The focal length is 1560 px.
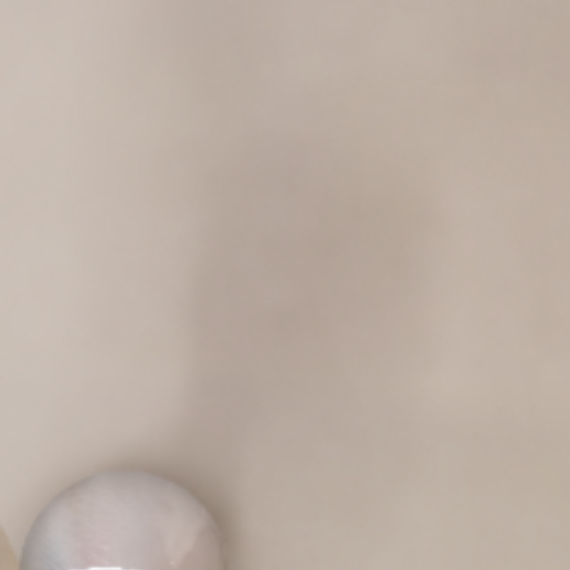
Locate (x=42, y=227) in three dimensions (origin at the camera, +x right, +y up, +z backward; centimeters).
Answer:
(-4.9, 1.2, -31.2)

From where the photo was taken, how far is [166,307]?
314mm

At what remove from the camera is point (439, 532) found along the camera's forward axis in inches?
12.57

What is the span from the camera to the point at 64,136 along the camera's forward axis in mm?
312

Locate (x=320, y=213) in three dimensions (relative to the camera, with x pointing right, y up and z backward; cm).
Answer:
(0.7, 1.5, -31.7)

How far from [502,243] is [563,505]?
2.12 inches

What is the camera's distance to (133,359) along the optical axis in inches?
12.35

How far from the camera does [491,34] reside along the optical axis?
0.32 meters

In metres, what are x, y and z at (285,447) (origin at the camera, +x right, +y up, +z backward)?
(0.000, -0.033, -0.317)

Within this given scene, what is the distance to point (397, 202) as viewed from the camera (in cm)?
31.8

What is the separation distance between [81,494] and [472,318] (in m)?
0.09

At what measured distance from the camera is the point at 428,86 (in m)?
0.32

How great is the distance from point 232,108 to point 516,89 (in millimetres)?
58

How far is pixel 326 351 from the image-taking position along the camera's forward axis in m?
0.32

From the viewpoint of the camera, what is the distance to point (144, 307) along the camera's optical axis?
314 mm
